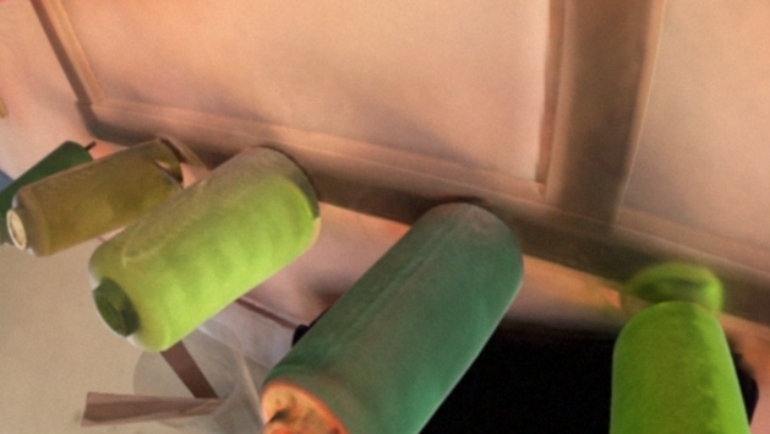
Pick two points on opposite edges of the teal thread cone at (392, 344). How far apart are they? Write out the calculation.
Real size ≈ 4.6 cm
Edge pixels: (341, 295), (445, 395)
Apparent size = √((445 − 341)² + (395 − 295)²) = 144 px
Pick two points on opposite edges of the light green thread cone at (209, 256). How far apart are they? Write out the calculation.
Real size ≈ 5.7 cm
Edge pixels: (169, 198), (237, 297)
Apparent size = √((237 − 169)² + (297 − 198)²) = 120 px
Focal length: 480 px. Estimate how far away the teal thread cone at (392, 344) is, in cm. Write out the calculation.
Distance from the camera = focal length × real size / apparent size = 480 × 4.6 / 144 = 15.3 cm
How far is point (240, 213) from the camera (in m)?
0.218
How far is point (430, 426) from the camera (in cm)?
22.8
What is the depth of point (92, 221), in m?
0.257
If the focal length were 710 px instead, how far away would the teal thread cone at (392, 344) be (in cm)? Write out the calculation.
Distance from the camera = focal length × real size / apparent size = 710 × 4.6 / 144 = 22.7 cm
